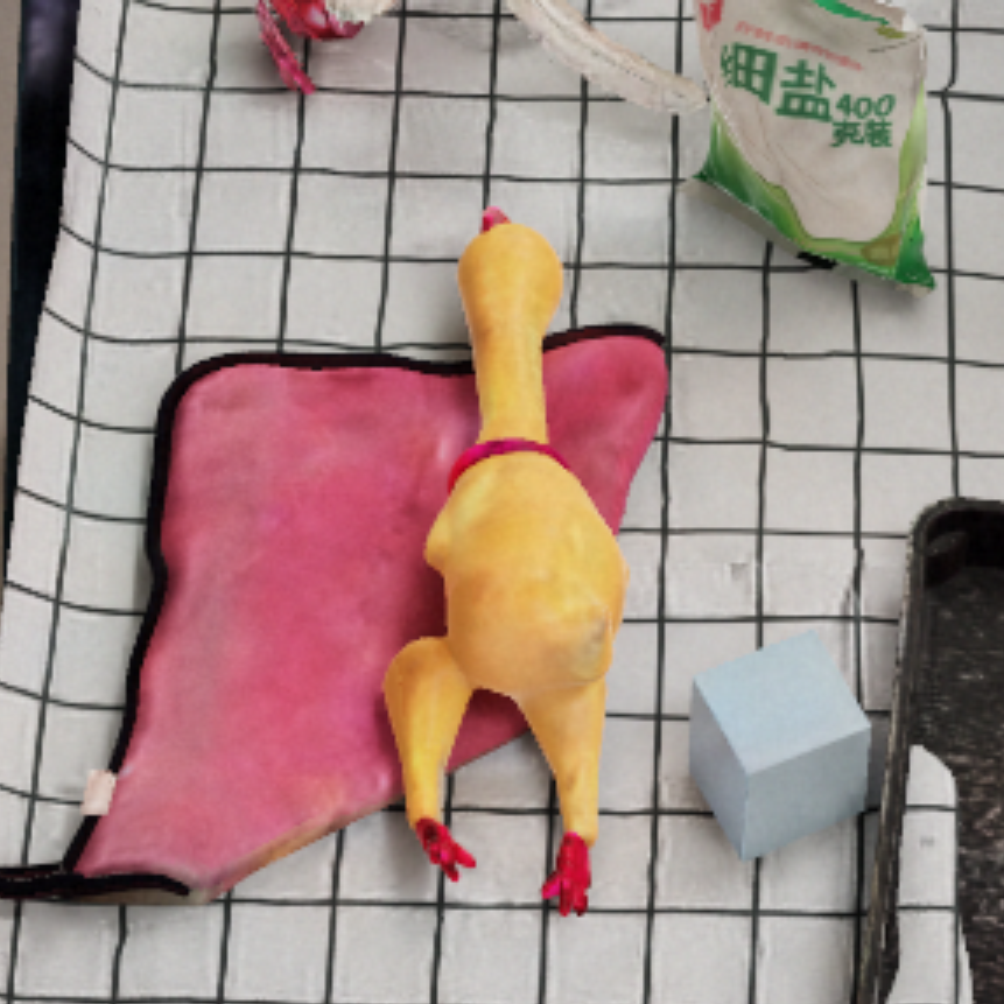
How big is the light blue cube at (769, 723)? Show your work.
Actual size ≈ 7.1 cm
Endpoints: (741, 657), (815, 832)
Apparent size = sqrt((815 - 741)^2 + (832 - 657)^2) = 190 px
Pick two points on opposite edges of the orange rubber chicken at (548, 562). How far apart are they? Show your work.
Actual size ≈ 7.7 cm
Endpoints: (427, 548), (629, 573)
Apparent size = sqrt((629 - 427)^2 + (573 - 548)^2) = 204 px
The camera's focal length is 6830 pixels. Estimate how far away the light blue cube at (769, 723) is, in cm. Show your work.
Depth = focal length * actual size / apparent size = 6830 * 7.1 / 190 = 255.2 cm
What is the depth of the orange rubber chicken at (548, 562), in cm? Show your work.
Depth = focal length * actual size / apparent size = 6830 * 7.7 / 204 = 257.8 cm
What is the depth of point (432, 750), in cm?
252.9
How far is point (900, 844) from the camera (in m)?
2.508
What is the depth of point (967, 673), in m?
2.584
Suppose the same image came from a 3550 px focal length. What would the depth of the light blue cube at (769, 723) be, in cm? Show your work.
Depth = focal length * actual size / apparent size = 3550 * 7.1 / 190 = 132.7 cm
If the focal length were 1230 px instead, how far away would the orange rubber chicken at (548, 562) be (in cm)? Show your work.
Depth = focal length * actual size / apparent size = 1230 * 7.7 / 204 = 46.4 cm
